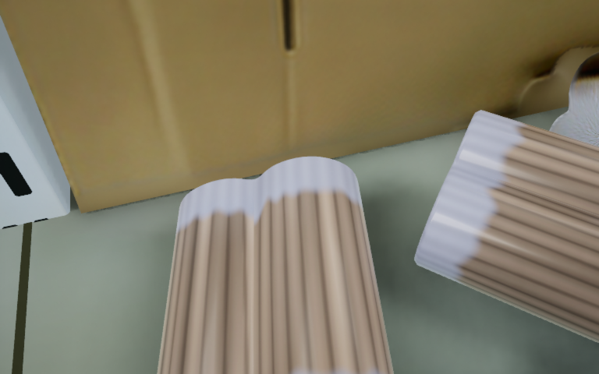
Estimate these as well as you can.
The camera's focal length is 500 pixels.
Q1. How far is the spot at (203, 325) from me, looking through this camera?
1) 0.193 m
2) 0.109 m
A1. 2

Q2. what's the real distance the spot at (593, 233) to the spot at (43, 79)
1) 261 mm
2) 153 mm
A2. 2

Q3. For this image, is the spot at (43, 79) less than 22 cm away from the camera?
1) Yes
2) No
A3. 1

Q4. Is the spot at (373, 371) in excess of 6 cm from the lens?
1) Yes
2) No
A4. 1

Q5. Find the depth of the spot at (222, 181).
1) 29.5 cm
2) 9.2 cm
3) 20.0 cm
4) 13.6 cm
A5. 4

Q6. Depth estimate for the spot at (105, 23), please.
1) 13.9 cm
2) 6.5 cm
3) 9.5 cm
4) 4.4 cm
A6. 1

